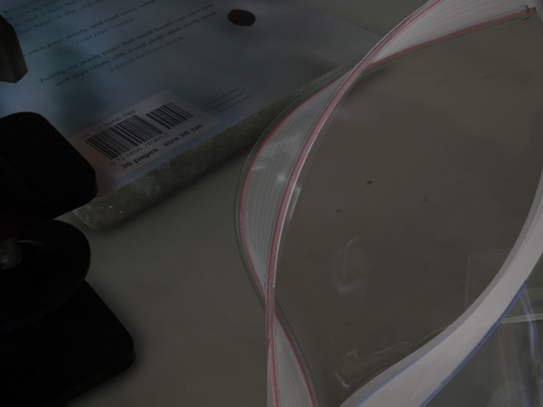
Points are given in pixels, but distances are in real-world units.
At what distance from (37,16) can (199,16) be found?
0.080 meters

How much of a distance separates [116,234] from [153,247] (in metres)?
0.016

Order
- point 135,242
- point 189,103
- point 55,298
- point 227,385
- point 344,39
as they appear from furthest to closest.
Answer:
point 344,39 > point 189,103 > point 135,242 > point 227,385 > point 55,298

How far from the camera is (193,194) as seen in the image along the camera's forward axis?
322mm

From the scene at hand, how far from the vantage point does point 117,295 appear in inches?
11.08

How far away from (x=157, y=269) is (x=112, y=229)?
2.9 centimetres

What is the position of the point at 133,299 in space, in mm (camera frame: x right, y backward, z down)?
(-46, -280, 32)

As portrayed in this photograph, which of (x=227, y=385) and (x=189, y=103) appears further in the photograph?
(x=189, y=103)

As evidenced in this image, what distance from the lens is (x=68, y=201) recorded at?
21.0 centimetres

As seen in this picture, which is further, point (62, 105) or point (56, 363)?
point (62, 105)

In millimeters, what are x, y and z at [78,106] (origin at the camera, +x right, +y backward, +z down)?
(-79, -346, -40)

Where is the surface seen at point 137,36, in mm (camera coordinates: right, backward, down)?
(-62, -390, -77)

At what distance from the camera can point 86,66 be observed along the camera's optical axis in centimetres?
37.1

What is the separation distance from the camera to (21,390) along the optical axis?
0.806 ft

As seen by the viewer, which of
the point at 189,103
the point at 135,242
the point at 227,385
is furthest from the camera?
the point at 189,103

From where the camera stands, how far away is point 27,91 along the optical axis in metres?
0.357

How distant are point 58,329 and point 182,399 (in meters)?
0.047

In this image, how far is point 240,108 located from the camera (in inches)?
13.33

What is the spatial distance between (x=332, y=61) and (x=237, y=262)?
11.6 cm

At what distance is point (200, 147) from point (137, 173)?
2.8 centimetres

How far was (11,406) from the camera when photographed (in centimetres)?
24.1

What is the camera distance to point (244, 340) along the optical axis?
0.263m

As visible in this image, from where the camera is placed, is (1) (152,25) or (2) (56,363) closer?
(2) (56,363)
